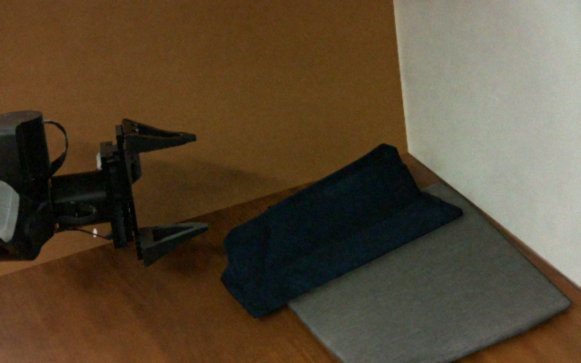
Question: Checking: how far is the dark blue folded cloth @ <375, 191> from the point at <462, 63>?
Answer: 18cm.

Question: What's the spatial distance between the point at <153, 175> and the point at <384, 42>?
Answer: 33cm.

Question: I'd like the distance from the camera to the point at <474, 307>.
Answer: 130cm.

